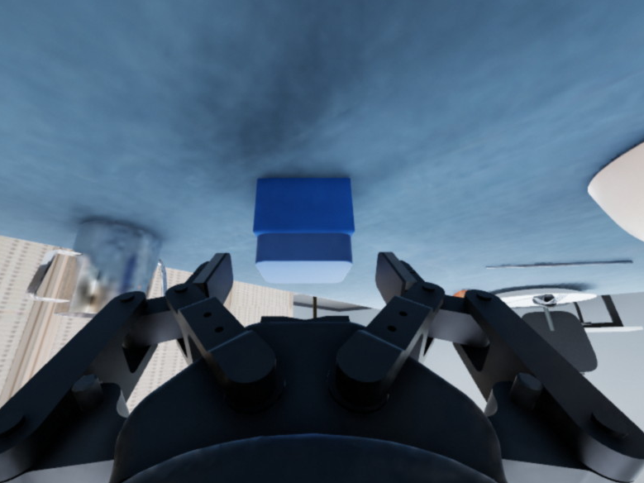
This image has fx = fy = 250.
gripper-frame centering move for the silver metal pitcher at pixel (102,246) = left: 17.4 cm, then down: 1.4 cm
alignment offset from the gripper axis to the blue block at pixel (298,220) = left: 0.3 cm, then up: 2.4 cm
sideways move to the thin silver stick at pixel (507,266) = right: 29.1 cm
